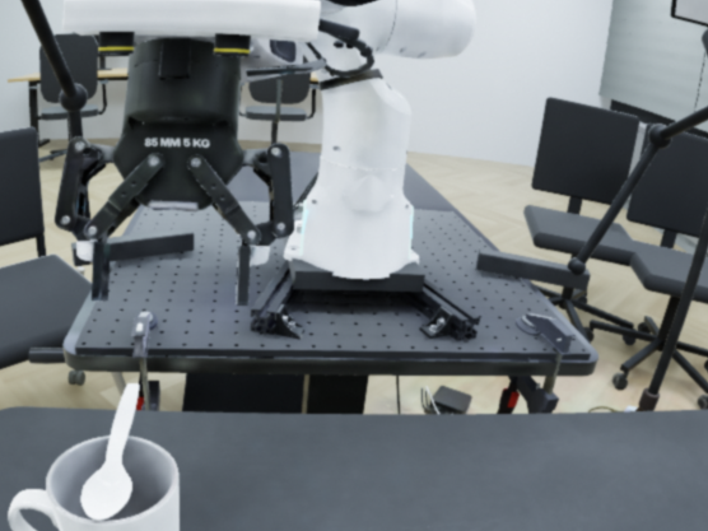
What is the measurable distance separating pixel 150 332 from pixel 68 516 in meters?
0.408

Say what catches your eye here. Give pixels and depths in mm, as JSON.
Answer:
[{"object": "white plastic spoon", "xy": [103, 483], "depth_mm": 340}]

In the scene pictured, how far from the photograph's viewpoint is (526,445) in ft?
2.045

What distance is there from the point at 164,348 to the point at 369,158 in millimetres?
330

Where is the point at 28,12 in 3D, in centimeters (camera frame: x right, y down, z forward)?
(-33.2, -27.9, 54.9)

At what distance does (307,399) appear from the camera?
799 mm

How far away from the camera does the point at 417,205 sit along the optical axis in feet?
4.554

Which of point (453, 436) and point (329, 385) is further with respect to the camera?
point (329, 385)

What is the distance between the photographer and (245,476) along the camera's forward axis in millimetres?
533

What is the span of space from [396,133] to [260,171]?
1.264ft

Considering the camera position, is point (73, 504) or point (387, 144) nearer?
point (73, 504)

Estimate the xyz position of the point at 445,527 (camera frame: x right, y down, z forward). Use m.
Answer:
(0.083, 0.227, 0.498)

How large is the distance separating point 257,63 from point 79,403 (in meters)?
1.690

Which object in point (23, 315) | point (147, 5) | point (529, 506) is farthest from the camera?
point (23, 315)

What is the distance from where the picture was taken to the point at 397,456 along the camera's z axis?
0.586 meters

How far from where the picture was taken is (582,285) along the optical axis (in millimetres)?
959

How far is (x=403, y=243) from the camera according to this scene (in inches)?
32.01

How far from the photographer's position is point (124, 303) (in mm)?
764
